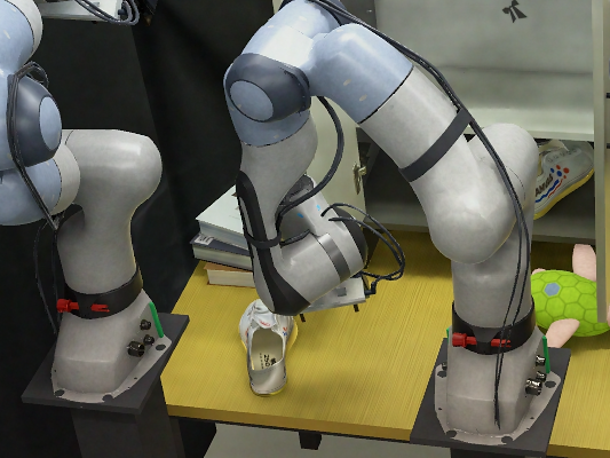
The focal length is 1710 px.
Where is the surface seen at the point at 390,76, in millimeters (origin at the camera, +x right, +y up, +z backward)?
(113, 201, -2260)

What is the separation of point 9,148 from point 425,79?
559 mm

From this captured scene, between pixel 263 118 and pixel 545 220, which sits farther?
pixel 545 220

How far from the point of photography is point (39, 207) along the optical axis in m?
2.272

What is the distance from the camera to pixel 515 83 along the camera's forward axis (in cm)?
315.4

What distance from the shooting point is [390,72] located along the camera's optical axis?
7.419ft

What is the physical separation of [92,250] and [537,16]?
103.4 centimetres

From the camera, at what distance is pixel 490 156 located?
2.318 m

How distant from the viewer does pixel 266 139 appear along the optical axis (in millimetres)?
2436

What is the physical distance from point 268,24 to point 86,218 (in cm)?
41.9

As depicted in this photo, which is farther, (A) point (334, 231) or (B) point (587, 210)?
(B) point (587, 210)

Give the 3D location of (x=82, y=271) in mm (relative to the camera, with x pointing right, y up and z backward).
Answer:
(-332, -64, -2566)

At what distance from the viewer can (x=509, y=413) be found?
240.3 centimetres

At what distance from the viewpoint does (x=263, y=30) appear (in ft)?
7.638

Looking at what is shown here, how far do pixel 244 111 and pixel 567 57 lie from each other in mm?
1028

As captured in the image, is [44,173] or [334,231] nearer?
[44,173]

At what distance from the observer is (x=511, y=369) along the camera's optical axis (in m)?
2.412
